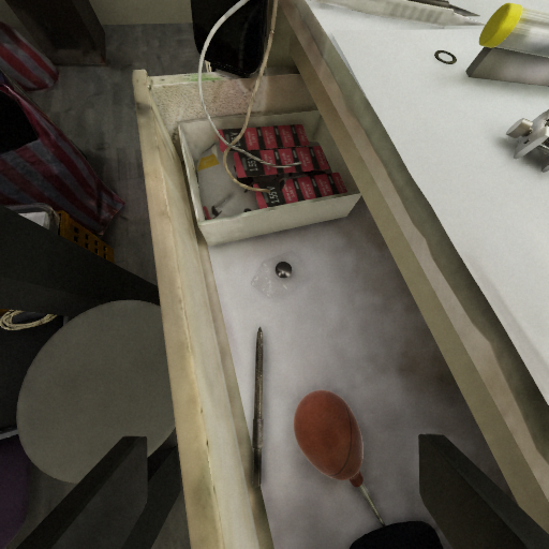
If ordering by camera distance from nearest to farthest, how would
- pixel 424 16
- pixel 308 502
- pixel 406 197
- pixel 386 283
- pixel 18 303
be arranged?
pixel 406 197 < pixel 424 16 < pixel 308 502 < pixel 386 283 < pixel 18 303

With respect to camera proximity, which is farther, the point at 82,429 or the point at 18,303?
the point at 18,303

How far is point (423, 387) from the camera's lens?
233mm

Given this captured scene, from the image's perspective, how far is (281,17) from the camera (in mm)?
232

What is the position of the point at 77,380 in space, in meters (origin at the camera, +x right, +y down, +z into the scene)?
(-0.365, 0.196, 0.352)

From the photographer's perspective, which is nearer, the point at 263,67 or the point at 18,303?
the point at 263,67

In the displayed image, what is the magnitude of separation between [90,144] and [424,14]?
1631 mm

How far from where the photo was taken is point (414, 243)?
110 millimetres

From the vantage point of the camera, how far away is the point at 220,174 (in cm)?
27.8

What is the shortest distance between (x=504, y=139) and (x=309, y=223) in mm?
198

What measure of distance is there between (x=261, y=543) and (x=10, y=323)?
0.835 meters

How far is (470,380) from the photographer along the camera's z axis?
129 mm

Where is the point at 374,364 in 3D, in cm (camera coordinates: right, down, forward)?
(12.6, 11.2, 23.8)

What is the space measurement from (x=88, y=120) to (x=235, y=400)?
1820mm

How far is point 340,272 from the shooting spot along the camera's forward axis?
274mm

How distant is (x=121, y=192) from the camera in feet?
3.356

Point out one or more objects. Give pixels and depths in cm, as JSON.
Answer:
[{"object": "grey flat strip", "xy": [481, 64], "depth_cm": 12.5}, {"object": "red rubber blower", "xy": [321, 428], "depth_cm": 16.2}, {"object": "battery packet", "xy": [309, 162], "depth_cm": 26.6}]

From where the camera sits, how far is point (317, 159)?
269 mm
